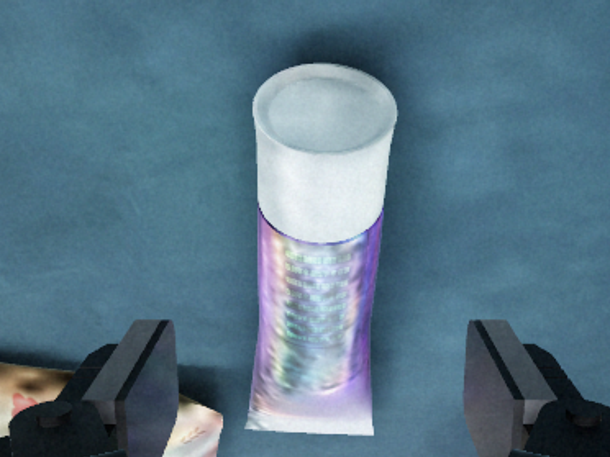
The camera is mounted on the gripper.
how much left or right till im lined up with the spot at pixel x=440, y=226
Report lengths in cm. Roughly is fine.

Right: 4 centimeters

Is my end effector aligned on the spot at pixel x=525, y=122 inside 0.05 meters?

Nope

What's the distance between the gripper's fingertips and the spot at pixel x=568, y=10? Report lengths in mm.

106 millimeters

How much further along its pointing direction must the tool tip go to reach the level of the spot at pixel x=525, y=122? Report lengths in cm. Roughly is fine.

7 centimeters

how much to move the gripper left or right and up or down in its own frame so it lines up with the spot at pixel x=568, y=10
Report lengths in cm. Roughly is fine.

Right: 6 centimeters, up: 7 centimeters

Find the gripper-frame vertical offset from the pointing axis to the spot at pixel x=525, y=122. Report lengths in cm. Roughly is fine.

Up: 4 centimeters

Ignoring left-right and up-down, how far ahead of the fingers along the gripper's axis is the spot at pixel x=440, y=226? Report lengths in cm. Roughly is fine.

9 centimeters

